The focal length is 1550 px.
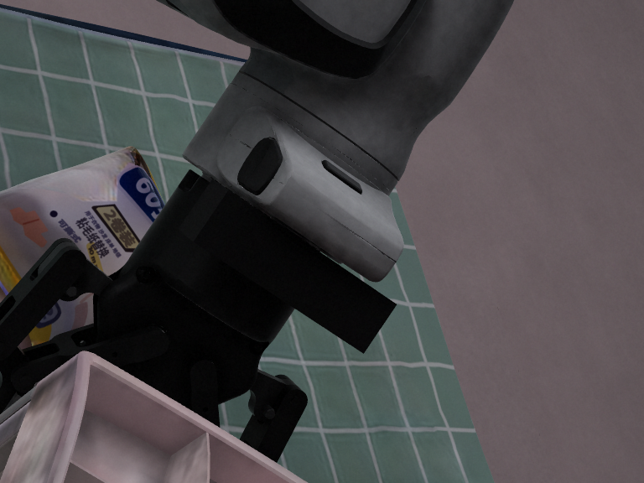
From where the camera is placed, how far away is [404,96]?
2.206ft

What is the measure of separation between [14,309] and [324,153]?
148mm

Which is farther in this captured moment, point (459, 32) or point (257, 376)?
point (257, 376)

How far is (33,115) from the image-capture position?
3.123ft

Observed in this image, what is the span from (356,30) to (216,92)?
0.46 meters

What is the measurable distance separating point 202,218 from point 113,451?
10.0 cm

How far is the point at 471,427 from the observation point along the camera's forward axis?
1.08 metres

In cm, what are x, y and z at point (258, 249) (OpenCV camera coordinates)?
(-2.5, 0.3, 62.4)

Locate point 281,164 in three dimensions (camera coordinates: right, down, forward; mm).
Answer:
(-16, -31, 624)

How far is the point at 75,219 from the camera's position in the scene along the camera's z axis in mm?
866

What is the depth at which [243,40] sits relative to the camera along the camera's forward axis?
0.63 metres

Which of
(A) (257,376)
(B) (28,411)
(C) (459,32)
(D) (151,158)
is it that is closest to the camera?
(B) (28,411)

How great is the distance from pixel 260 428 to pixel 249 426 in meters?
0.01

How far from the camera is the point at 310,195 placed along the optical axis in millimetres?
617

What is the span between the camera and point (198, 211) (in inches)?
24.78

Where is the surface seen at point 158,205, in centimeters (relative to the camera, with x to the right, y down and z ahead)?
(-9.6, -2.2, 91.5)

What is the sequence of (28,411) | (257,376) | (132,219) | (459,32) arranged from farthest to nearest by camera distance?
(132,219) → (257,376) → (459,32) → (28,411)

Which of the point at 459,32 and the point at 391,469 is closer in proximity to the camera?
the point at 459,32

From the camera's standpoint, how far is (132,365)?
687mm

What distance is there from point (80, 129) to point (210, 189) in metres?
0.36

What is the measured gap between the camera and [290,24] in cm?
61.2

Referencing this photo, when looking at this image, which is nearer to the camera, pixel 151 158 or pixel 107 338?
pixel 107 338

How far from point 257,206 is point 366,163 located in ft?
0.17
